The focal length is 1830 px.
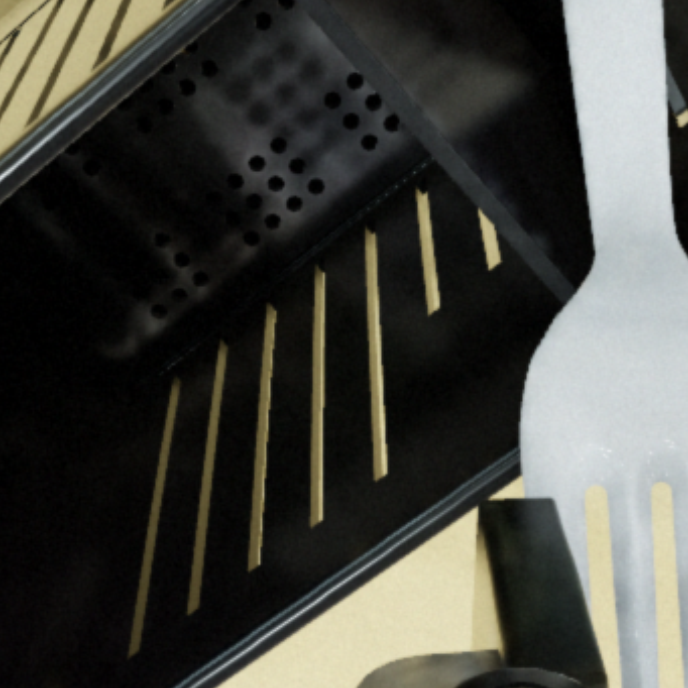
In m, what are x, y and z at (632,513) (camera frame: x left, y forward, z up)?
(-0.026, 0.164, -0.015)

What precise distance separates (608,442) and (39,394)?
0.141 meters

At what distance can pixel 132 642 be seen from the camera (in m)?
0.230

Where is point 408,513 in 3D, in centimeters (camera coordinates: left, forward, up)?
(-0.7, 20.2, -1.9)

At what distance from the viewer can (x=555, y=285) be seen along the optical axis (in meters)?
0.188

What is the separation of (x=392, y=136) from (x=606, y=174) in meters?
0.094

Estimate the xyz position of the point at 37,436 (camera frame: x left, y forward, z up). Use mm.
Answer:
(46, 279, -14)

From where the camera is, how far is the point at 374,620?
1.140 ft

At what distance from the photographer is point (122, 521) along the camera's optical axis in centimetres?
26.1

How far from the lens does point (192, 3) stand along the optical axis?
0.573ft

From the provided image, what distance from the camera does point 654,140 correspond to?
192 mm

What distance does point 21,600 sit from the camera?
0.805 ft

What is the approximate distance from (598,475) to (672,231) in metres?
0.031

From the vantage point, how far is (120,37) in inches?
7.70

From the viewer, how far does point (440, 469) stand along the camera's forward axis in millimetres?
205

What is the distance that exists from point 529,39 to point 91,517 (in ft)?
0.313

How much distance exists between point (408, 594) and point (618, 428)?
0.600 feet
